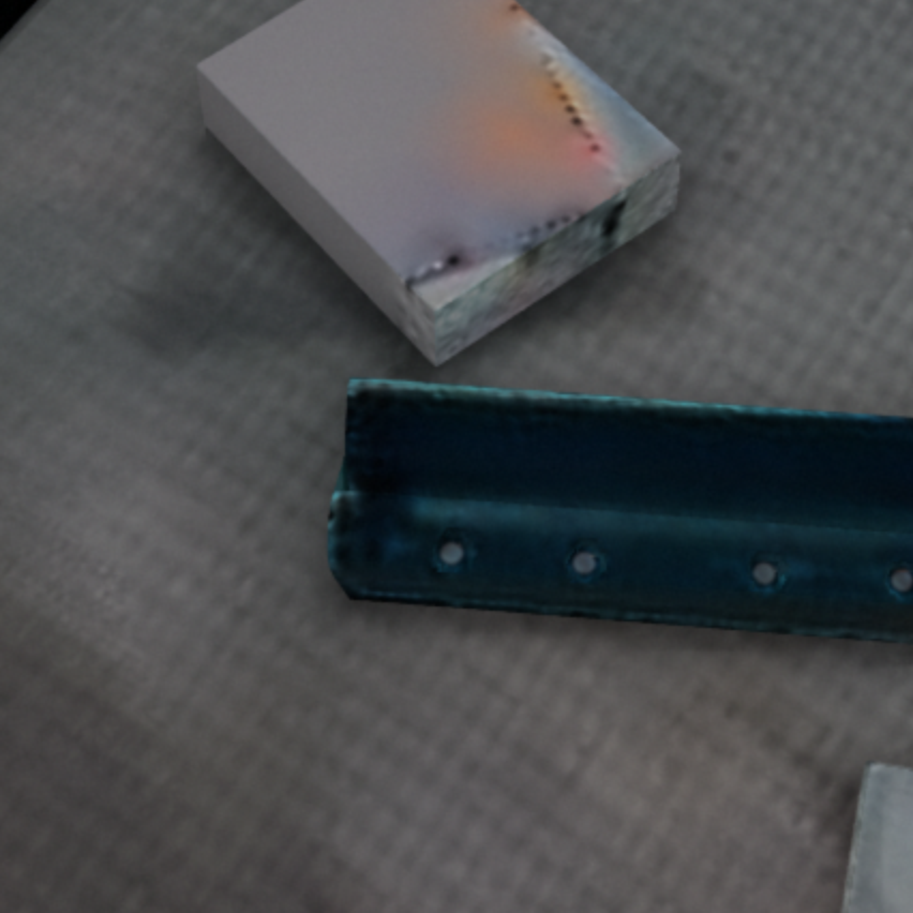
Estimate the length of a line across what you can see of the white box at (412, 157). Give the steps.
Physical size ≈ 9.9 cm
Edge pixels: (320, 246), (547, 30)
Size in the image = √((547 − 320)² + (246 − 30)²) = 313 px
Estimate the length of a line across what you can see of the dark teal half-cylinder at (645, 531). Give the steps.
Physical size ≈ 6.6 cm
Edge pixels: (639, 621), (656, 398)
Size in the image = √((656 − 639)² + (621 − 398)²) = 224 px
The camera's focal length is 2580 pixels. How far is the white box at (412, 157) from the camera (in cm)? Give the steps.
Distance = focal length × physical size ÷ size in the image = 2580 × 9.9 ÷ 313 = 81.6 cm
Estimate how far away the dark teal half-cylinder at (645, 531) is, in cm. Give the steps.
Distance = focal length × physical size ÷ size in the image = 2580 × 6.6 ÷ 224 = 76.0 cm
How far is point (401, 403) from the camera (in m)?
0.742
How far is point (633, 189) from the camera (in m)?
0.776
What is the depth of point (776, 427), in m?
0.734
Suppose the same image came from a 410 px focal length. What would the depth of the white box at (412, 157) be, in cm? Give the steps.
Distance = focal length × physical size ÷ size in the image = 410 × 9.9 ÷ 313 = 13.0 cm
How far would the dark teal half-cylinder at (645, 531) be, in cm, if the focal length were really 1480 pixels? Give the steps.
Distance = focal length × physical size ÷ size in the image = 1480 × 6.6 ÷ 224 = 43.6 cm
